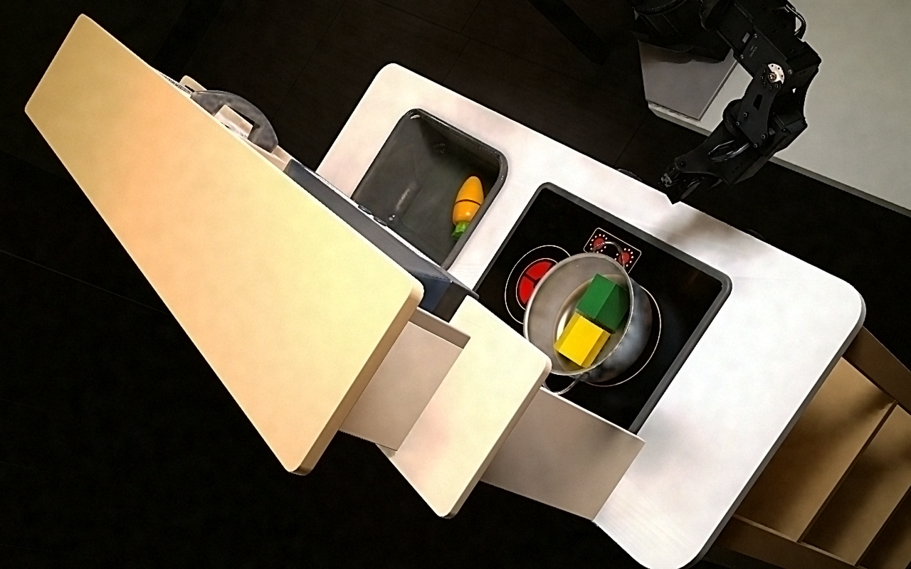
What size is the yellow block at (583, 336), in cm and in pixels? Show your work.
Actual size ≈ 4.1 cm
Endpoints: (569, 359), (593, 322)
Size in pixels = sqrt((593 - 569)^2 + (359 - 322)^2) = 44 px
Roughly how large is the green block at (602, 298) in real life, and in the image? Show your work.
Actual size ≈ 4.5 cm
Endpoints: (586, 289), (625, 313)
Size in pixels = sqrt((625 - 586)^2 + (313 - 289)^2) = 46 px
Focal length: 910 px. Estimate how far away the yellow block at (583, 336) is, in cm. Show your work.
Depth = focal length * actual size / size in pixels = 910 * 4.1 / 44 = 84.8 cm
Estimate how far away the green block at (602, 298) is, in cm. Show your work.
Depth = focal length * actual size / size in pixels = 910 * 4.5 / 46 = 89.0 cm
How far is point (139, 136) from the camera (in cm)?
79.0
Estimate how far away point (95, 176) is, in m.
0.822
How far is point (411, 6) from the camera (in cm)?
233.6
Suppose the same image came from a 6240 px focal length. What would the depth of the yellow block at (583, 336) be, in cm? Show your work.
Depth = focal length * actual size / size in pixels = 6240 * 4.1 / 44 = 581.5 cm
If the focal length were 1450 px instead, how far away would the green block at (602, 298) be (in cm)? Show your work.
Depth = focal length * actual size / size in pixels = 1450 * 4.5 / 46 = 141.8 cm
